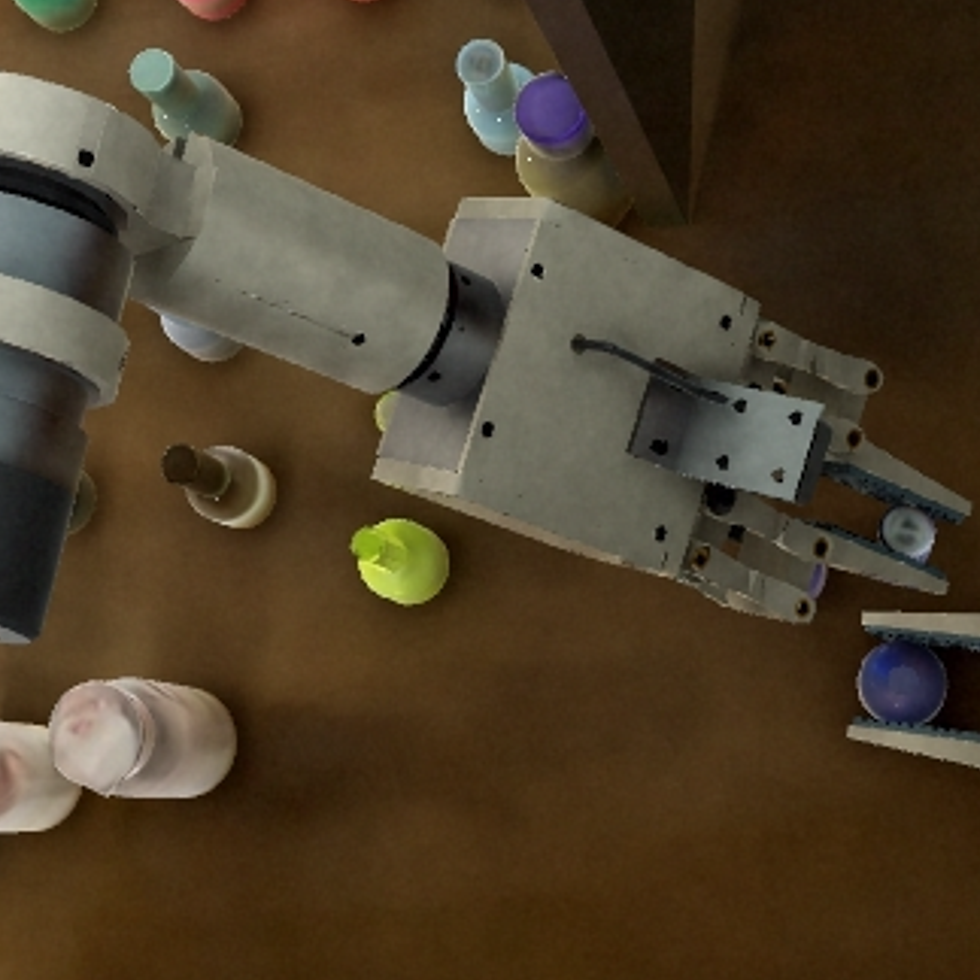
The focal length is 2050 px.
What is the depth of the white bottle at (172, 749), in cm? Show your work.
Physical size ≈ 4.2 cm
Opposite edges: (172, 686), (172, 797)
Apparent size = 797 − 686 = 111 px
Depth = focal length × physical size ÷ apparent size = 2050 × 4.2 ÷ 111 = 77.6 cm
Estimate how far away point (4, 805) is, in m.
0.736
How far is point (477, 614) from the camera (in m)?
0.769
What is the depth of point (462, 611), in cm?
77.1
